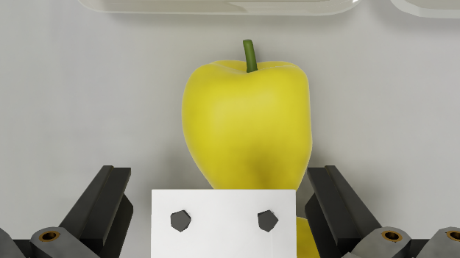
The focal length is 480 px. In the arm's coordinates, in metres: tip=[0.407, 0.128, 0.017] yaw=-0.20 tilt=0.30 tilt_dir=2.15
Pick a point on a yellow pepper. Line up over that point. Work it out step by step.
Yellow pepper: at (235, 108)
Where the gripper would land: (229, 164)
Error right in the picture: about 0.004 m
Error up in the picture: about 0.029 m
Picture right, in the arm's axes = (cos(yaw), sin(yaw)) = (cos(-0.20), sin(-0.20)) = (0.980, -0.199)
Picture up, in the arm's axes = (-sin(yaw), cos(yaw)) = (0.199, 0.980)
Move = error right * picture right + error up * picture up = 0.004 * (0.980, -0.199) + 0.029 * (0.199, 0.980) = (0.010, 0.028) m
Goal = tip + move = (0.407, 0.128) + (0.010, 0.028) = (0.417, 0.156) m
Length of the move = sqrt(0.010^2 + 0.028^2) = 0.030 m
Already lined up (within 0.02 m)? 0.030 >= 0.02, so no
